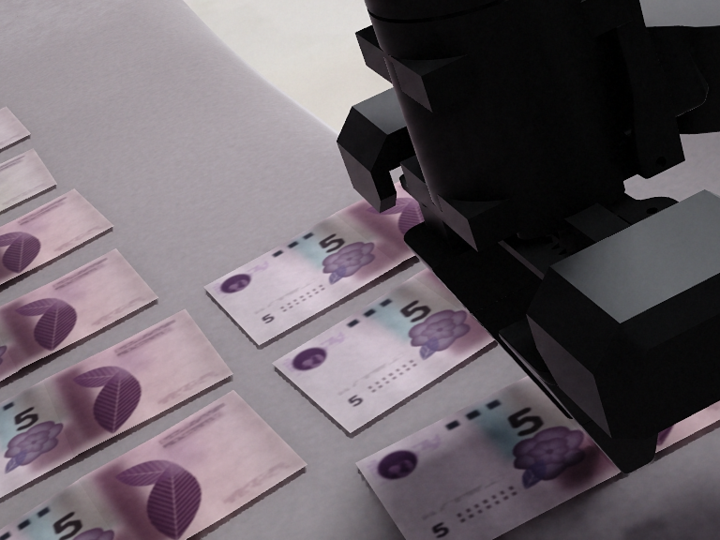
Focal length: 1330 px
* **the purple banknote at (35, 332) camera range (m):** 0.60
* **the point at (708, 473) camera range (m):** 0.41
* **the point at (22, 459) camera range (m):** 0.52
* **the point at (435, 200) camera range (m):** 0.36
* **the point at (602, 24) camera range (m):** 0.33
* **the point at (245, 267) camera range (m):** 0.59
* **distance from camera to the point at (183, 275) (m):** 0.61
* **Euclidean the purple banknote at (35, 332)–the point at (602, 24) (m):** 0.35
